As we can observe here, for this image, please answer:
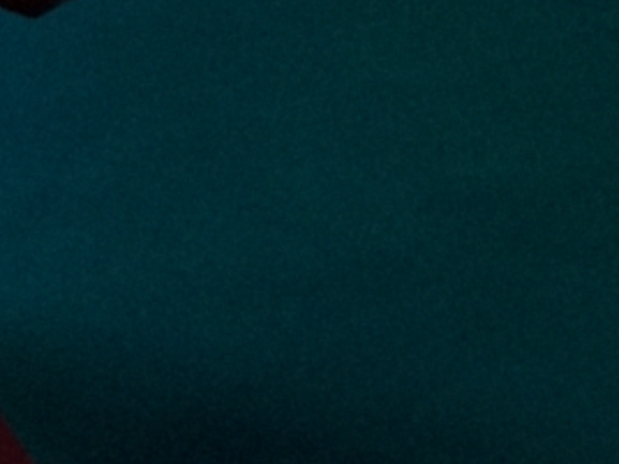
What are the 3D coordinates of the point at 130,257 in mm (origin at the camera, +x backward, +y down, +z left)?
(-2828, 12, 82)

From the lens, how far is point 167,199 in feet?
9.373

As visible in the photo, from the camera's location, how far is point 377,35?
2.937 metres

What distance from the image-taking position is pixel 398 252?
2.822 metres

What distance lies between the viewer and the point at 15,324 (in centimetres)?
279.8

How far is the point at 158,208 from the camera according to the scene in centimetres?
285.2

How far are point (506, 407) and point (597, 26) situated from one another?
10.45 inches

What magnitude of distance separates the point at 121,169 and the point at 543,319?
225mm

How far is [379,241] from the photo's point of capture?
2828mm

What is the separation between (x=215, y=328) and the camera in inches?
109.83

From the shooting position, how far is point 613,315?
2.783 meters

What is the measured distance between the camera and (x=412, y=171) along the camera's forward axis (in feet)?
9.393

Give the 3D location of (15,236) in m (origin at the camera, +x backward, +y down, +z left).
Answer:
(-2.843, 0.002, 0.136)

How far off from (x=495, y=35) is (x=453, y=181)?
0.347 feet

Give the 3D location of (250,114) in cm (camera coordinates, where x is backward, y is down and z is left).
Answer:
(-289.9, -5.5, 2.8)
